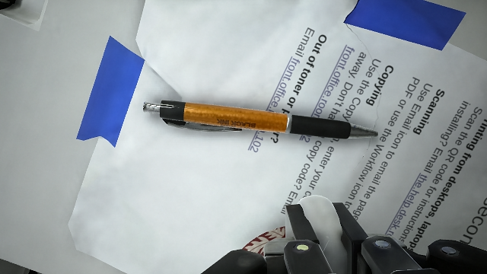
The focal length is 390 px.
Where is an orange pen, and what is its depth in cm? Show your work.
Position in the image: (262, 116)
Opposite edges: (184, 111), (378, 134)
Apparent size = √((378 - 184)² + (134 - 111)²) = 195 px
Real size ≈ 11.6 cm
Distance = focal length · real size / apparent size = 390 · 11.6 / 195 = 23.2 cm
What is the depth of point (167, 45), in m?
0.220
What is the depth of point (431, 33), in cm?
22.6
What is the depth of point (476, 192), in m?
0.248
